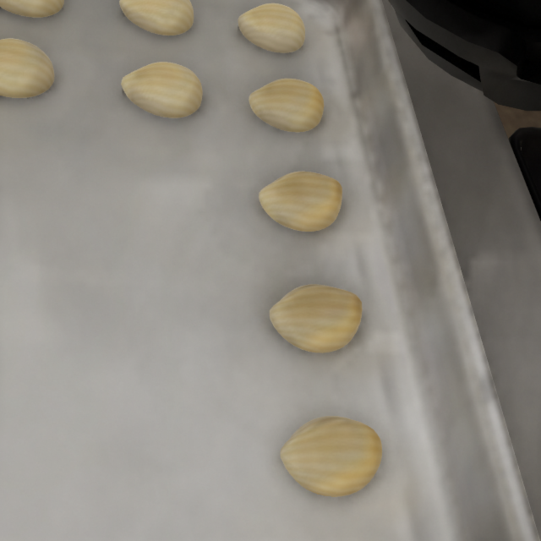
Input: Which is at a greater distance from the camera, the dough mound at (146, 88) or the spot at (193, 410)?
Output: dough mound at (146, 88)
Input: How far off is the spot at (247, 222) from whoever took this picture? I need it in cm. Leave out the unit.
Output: 32.0
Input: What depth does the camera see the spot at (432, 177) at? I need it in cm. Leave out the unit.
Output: 32.6
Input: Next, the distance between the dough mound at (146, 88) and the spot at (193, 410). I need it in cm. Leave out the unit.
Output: 15.3
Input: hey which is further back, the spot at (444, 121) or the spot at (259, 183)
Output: spot at (444, 121)
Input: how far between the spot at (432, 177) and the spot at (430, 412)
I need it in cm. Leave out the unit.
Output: 10.4
